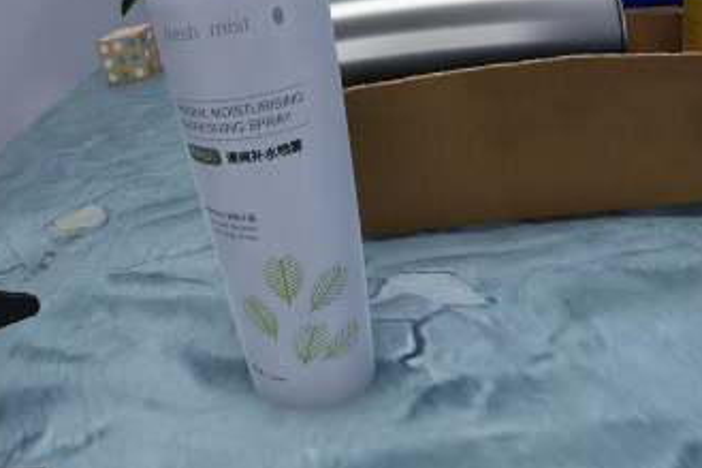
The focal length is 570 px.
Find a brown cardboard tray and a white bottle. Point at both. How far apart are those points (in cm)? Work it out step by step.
Brown cardboard tray: at (485, 116), depth ≈ 22.5 cm
White bottle: at (272, 39), depth ≈ 11.9 cm
Gap across the image ≈ 9.0 cm
Depth gap = 22.5 − 11.9 = 10.6 cm
Total distance = √(gap across the image² + depth gap²) = √(9.0² + 10.6²) = 13.9 cm
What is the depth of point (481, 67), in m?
0.212
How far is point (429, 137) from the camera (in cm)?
23.5
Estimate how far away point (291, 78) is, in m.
0.125
